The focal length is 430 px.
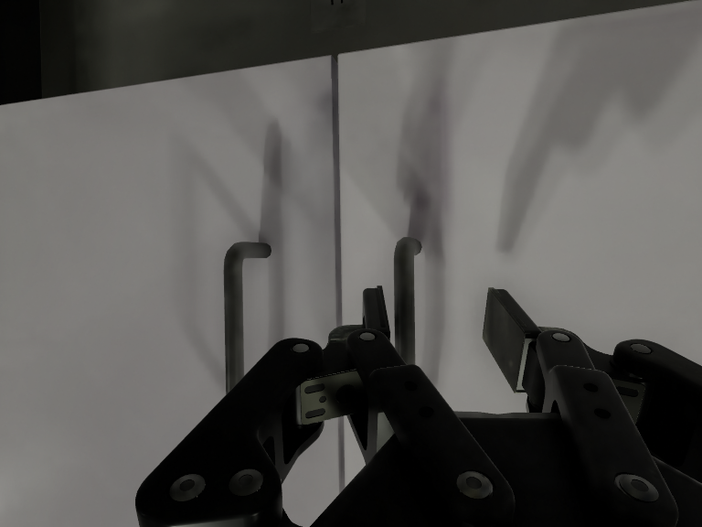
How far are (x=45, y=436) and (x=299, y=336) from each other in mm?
178

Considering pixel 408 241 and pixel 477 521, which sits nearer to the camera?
pixel 477 521

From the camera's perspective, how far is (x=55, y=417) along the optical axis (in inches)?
10.00

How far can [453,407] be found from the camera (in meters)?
0.19

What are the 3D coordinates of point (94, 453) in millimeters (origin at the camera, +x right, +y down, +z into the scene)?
(-148, 110, 246)

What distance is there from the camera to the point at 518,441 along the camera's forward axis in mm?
86

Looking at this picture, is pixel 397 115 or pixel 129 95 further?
pixel 129 95

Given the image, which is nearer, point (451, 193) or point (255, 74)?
point (451, 193)

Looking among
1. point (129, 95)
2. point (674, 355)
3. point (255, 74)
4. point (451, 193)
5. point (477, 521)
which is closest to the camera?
point (477, 521)

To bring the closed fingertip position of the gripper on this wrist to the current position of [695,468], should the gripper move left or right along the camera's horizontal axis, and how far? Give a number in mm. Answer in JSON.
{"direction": "right", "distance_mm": 50}

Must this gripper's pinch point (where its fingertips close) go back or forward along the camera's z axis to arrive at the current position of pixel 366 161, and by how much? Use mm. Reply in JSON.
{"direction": "forward", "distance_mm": 31}

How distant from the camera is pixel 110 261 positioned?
24.1 cm

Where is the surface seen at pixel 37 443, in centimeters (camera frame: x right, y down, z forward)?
(-18.9, 10.9, 25.8)

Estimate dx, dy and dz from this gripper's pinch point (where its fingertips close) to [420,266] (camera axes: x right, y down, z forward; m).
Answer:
(0.000, -0.017, 0.025)

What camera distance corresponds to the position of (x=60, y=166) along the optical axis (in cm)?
25.0

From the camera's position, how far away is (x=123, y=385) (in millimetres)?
240

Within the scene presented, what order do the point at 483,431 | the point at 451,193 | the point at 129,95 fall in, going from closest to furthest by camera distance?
the point at 483,431, the point at 451,193, the point at 129,95

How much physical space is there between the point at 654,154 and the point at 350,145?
126 mm

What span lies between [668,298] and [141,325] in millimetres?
252

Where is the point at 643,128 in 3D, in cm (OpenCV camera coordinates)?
(11.6, -5.4, 17.0)

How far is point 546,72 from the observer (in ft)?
0.59

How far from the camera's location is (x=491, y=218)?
18.6 centimetres

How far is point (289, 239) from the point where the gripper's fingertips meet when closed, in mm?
82

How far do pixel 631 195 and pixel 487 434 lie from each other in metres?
0.13

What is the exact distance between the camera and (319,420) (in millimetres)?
118

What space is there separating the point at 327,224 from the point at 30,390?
0.699 feet
